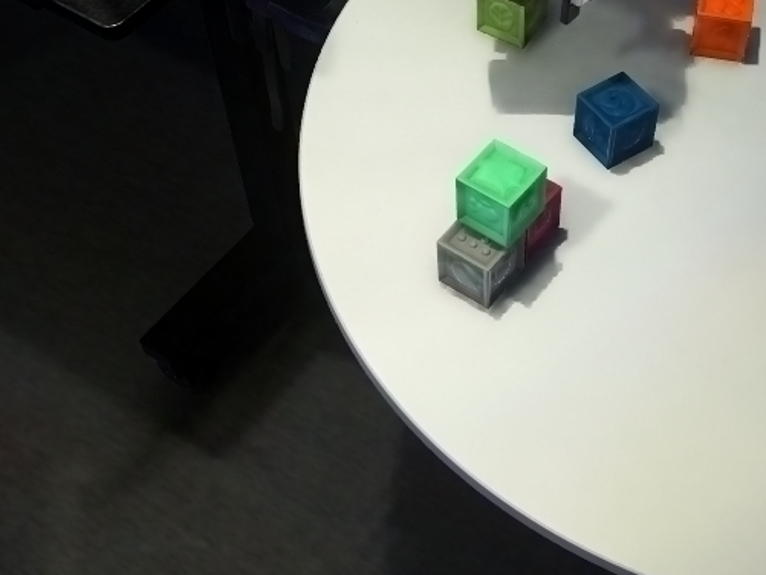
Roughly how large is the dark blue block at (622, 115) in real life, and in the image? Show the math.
Real size ≈ 8.3 cm
Endpoints: (578, 140), (653, 99)
Apparent size = √((653 − 578)² + (140 − 99)²) = 85 px
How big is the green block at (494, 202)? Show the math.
Real size ≈ 7.6 cm
Endpoints: (478, 232), (522, 152)
Apparent size = √((522 − 478)² + (232 − 152)²) = 91 px
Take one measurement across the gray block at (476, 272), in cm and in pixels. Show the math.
Real size ≈ 5.8 cm
Endpoints: (472, 299), (483, 235)
Apparent size = √((483 − 472)² + (299 − 235)²) = 65 px
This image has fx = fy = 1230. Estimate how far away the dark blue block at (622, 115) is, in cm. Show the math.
Distance from the camera = focal length × real size / apparent size = 1230 × 8.3 / 85 = 120.1 cm
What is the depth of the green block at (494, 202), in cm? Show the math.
Distance from the camera = focal length × real size / apparent size = 1230 × 7.6 / 91 = 102.7 cm
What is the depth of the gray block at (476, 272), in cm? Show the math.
Distance from the camera = focal length × real size / apparent size = 1230 × 5.8 / 65 = 109.8 cm
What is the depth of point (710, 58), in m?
1.23
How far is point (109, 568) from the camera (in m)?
1.71
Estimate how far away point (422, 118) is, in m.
1.17
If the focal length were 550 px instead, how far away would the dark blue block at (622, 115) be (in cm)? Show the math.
Distance from the camera = focal length × real size / apparent size = 550 × 8.3 / 85 = 53.7 cm
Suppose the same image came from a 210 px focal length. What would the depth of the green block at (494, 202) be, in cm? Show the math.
Distance from the camera = focal length × real size / apparent size = 210 × 7.6 / 91 = 17.5 cm
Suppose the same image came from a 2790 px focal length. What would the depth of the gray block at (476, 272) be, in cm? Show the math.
Distance from the camera = focal length × real size / apparent size = 2790 × 5.8 / 65 = 249.0 cm
